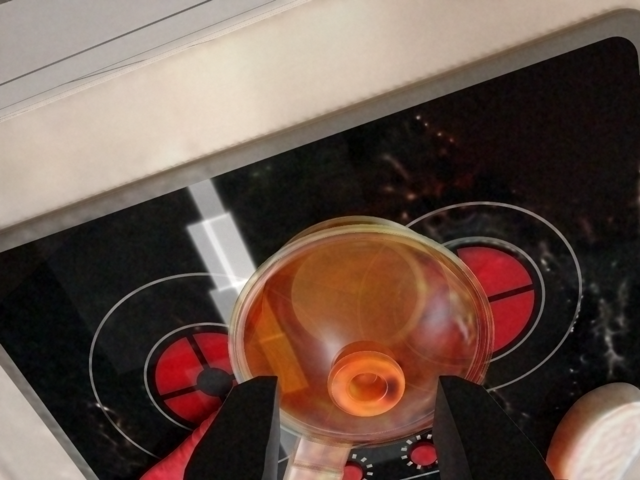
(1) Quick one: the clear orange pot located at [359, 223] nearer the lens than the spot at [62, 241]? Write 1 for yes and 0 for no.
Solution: 1
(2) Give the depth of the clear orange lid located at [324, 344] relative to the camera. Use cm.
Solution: 16.1 cm.
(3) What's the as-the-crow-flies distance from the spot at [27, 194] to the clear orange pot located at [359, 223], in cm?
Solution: 12.6 cm.
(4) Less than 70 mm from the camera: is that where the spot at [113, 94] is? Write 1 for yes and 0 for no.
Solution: 0
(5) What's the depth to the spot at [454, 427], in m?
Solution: 0.125 m.
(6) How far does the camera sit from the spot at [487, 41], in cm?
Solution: 17.4 cm.
